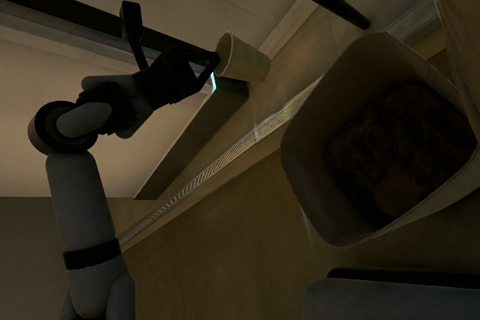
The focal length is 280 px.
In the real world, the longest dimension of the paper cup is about 92 mm.
